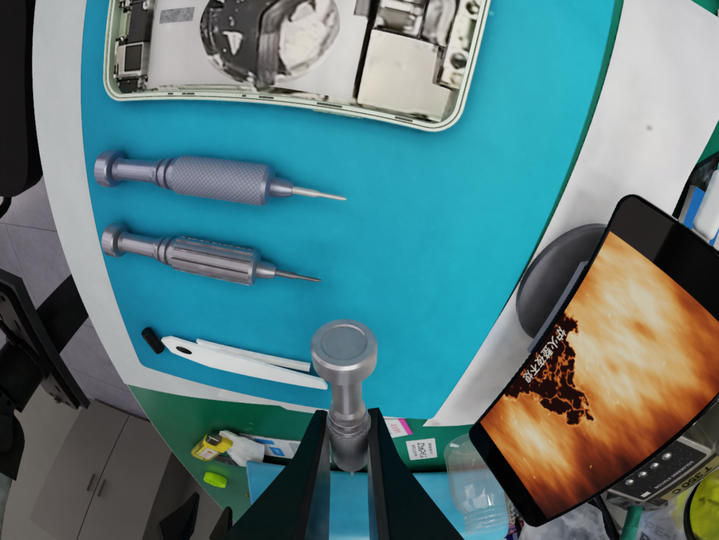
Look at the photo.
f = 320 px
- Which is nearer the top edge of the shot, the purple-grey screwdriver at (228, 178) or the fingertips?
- The purple-grey screwdriver at (228, 178) is closer to the top edge than the fingertips.
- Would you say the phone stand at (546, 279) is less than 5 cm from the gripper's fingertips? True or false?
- False
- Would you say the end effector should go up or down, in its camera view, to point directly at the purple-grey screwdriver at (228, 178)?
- Up from the camera's view.
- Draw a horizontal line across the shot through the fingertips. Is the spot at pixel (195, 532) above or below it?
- The spot at pixel (195, 532) appears below the fingertips in the shot.
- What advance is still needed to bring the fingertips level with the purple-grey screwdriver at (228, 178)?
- 1.2 cm ahead.
